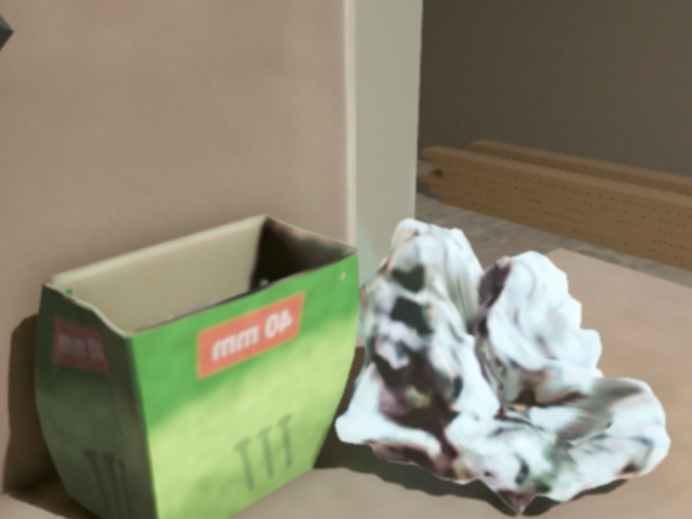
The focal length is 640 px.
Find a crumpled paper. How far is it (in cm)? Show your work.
Position in the image: (492, 403)
Opposite edges: (469, 482), (554, 265)
Apparent span = sqrt((554 - 469)**2 + (482 - 265)**2) = 233 px
Physical span ~ 7.9 cm
Distance = focal length * physical span / apparent span = 640 * 7.9 / 233 = 21.7 cm
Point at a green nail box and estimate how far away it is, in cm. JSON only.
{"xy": [204, 334], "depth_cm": 16.7}
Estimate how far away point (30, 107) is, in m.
0.18
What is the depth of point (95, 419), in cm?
18.2
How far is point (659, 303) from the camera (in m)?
0.34
